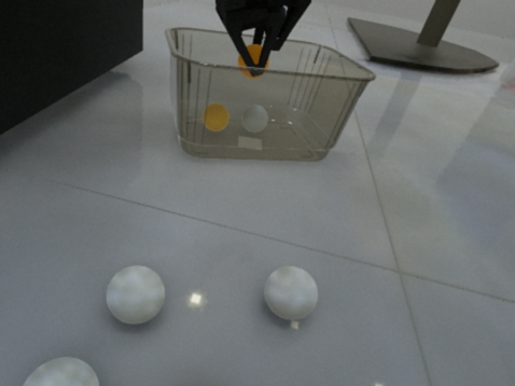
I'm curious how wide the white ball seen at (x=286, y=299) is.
0.039 meters wide.
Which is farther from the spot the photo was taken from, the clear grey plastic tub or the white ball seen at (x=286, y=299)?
The clear grey plastic tub is the farther one.
